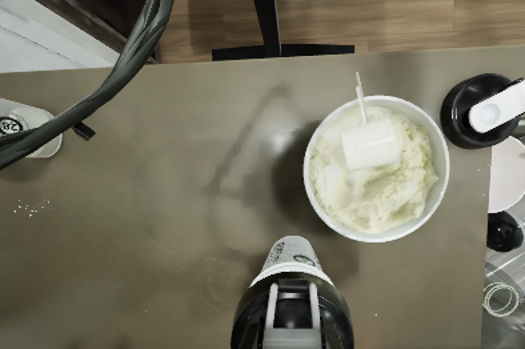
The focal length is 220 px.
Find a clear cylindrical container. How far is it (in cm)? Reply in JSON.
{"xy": [521, 227], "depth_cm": 41.7}
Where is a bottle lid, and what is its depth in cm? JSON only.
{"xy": [476, 111], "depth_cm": 25.5}
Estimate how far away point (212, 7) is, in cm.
113.5
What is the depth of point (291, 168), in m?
0.311
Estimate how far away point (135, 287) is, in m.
0.333
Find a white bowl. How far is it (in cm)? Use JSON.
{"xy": [369, 101], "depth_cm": 23.8}
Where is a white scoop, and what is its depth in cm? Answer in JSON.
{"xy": [376, 145], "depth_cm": 20.2}
